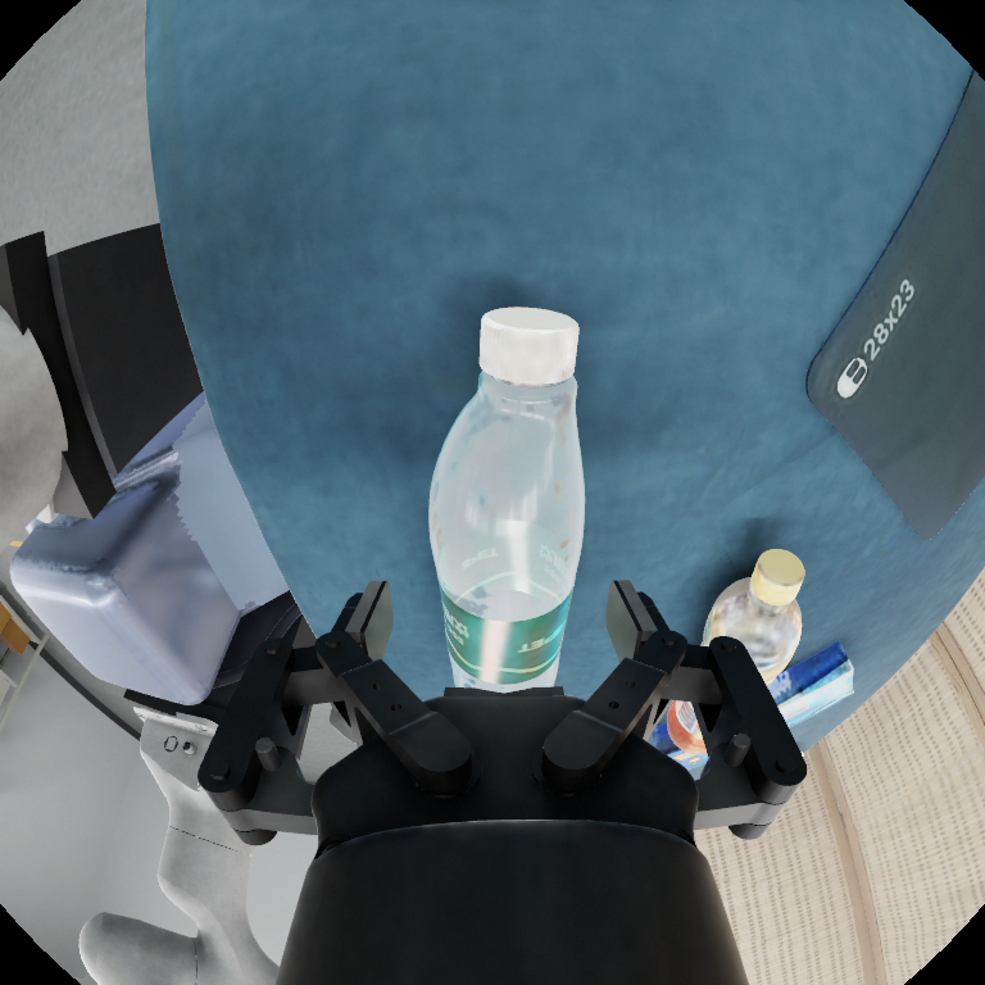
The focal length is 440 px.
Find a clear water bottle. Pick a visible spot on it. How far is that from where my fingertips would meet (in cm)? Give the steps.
Where the fingertips would meet: at (500, 595), depth ≈ 17.3 cm
Clear water bottle: at (503, 577), depth ≈ 15.5 cm
Forward = object depth − fingertip depth = 15.5 − 17.3 = -1.8 cm
Right of the fingertips ≈ 0.1 cm
Down from the fingertips ≈ -1.1 cm
Total distance = √(forward² + right² + down²) = √((-1.8)² + 0.1² + (-1.1)²) = 2.1 cm
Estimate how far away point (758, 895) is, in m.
0.579
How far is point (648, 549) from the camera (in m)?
0.235
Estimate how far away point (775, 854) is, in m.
0.646
